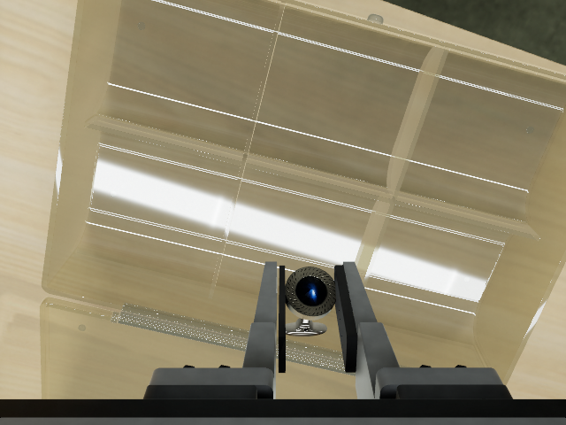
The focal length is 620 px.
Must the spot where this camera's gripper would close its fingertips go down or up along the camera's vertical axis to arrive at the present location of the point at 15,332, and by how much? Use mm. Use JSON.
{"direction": "down", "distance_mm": 32}

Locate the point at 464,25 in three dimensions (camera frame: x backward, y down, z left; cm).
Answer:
(-81.6, -24.8, -24.1)

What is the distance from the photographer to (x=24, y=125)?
0.815ft

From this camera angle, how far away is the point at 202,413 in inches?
4.63

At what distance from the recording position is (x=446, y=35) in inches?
9.22

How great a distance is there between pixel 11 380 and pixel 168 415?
0.697 ft

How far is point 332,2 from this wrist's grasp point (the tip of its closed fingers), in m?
0.104

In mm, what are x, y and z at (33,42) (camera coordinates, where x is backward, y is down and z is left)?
(-236, -65, 96)

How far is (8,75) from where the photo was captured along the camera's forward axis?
0.791 feet

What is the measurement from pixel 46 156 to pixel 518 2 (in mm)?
729

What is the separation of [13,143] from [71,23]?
56 mm

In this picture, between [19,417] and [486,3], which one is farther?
[486,3]

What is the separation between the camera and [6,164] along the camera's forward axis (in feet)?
0.835

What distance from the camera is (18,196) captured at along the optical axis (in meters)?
0.260

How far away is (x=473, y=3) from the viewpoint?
80.6 cm

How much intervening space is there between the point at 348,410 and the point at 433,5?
777mm

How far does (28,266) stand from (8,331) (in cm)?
3.7

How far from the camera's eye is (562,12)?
2.653ft

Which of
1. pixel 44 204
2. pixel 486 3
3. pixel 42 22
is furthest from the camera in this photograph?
pixel 486 3

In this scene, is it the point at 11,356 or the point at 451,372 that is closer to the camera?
the point at 451,372

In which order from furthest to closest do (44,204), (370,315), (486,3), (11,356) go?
1. (486,3)
2. (11,356)
3. (44,204)
4. (370,315)

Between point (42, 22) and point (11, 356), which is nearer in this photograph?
point (42, 22)

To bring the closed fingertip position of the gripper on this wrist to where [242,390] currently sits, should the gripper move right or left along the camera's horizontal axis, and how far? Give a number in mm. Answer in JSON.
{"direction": "left", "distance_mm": 18}

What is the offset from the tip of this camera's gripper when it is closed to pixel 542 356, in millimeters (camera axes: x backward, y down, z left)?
(-73, 44, -112)

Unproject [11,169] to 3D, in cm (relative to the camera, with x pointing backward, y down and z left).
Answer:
(-25.5, -1.8, 11.3)

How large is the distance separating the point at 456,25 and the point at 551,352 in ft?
2.047

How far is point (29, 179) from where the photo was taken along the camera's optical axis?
0.843 feet
